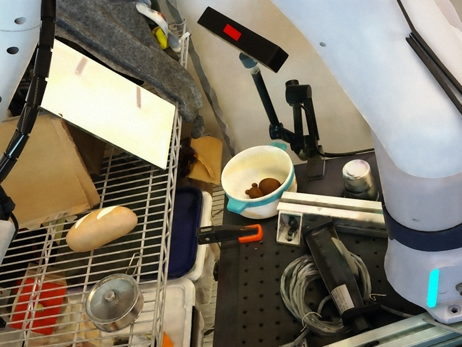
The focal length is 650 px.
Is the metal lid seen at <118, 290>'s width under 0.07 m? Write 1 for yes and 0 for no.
0
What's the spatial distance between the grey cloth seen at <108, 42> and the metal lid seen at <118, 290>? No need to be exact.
0.6 m.
